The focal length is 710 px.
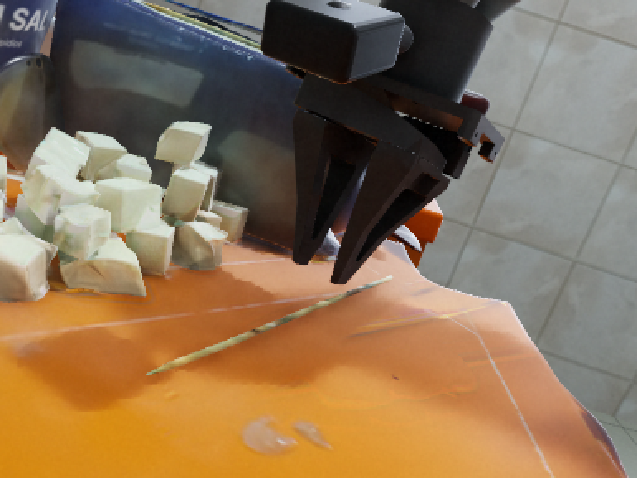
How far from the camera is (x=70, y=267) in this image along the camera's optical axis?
0.331 meters

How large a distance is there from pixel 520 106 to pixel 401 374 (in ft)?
5.743

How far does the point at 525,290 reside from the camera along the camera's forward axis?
2.143 metres

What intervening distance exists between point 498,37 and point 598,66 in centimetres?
27.6

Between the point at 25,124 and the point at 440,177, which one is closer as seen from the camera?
the point at 440,177

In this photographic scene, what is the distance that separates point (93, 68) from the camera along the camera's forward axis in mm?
459

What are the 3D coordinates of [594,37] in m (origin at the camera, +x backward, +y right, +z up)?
(-1.921, 0.729, 0.535)

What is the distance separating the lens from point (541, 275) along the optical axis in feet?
6.977

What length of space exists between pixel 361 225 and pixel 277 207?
14.3 cm

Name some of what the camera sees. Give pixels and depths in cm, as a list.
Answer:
- white cube [156, 248]: 37.8 cm
- bare bamboo skewer [239, 339]: 33.7 cm

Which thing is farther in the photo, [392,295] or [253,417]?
[392,295]

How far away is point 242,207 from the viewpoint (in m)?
0.472

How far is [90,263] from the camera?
1.098ft

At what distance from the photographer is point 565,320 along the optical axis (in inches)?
85.20

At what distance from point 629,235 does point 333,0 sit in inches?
78.97

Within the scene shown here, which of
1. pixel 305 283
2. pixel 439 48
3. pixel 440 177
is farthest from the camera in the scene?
pixel 305 283

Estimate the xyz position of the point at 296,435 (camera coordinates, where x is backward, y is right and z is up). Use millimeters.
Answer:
(-286, -9, -79)

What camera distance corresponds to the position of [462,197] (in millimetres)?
2069
